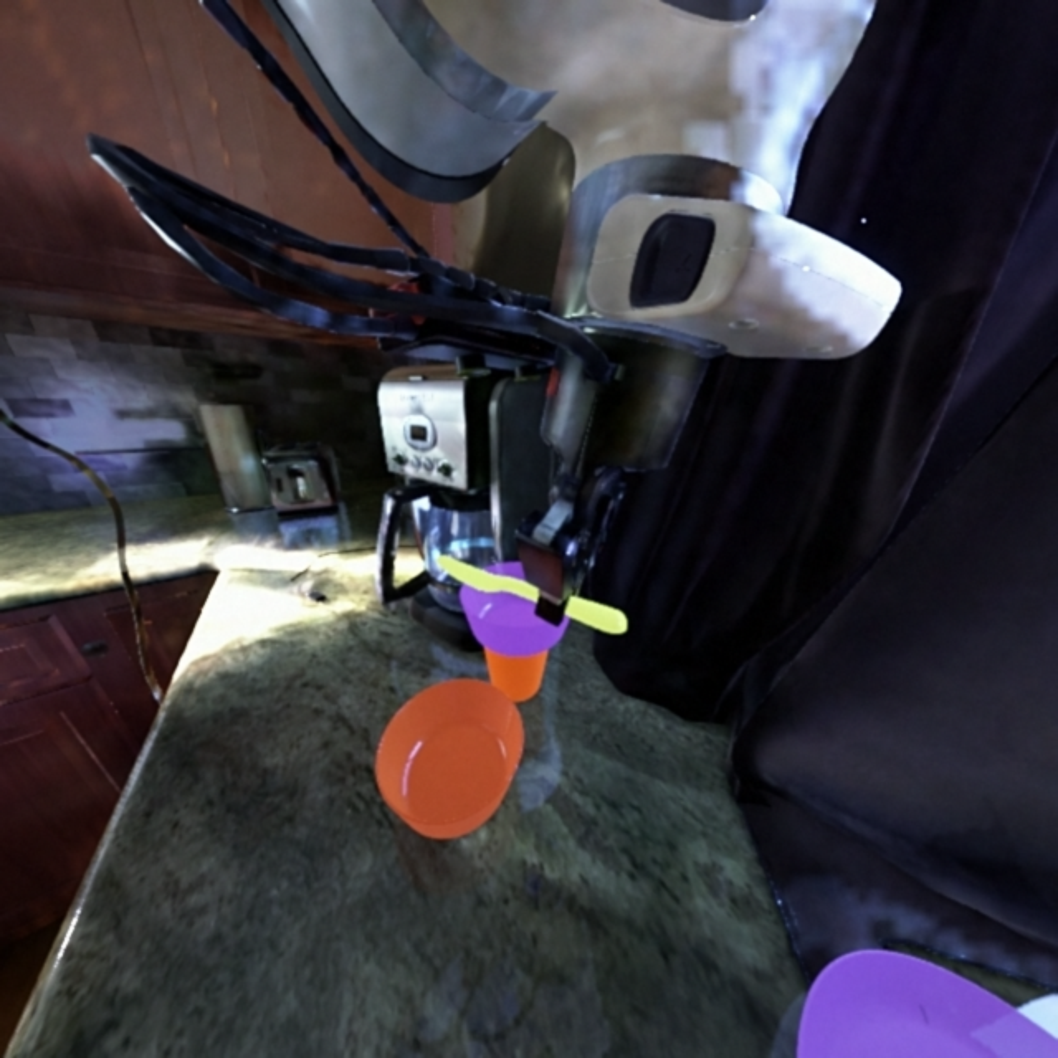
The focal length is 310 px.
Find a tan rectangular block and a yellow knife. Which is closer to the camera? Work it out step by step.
Tan rectangular block: at (228, 460), depth: about 84.8 cm
Yellow knife: at (452, 569), depth: about 27.4 cm
Compare the depths: 27.4 < 84.8
Answer: yellow knife
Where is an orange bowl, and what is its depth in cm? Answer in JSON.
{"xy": [462, 759], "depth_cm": 29.2}
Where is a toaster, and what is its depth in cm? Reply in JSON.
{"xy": [301, 490], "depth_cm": 85.0}
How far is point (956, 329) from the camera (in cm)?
18.9
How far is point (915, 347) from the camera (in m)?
0.208
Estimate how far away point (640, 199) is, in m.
0.101
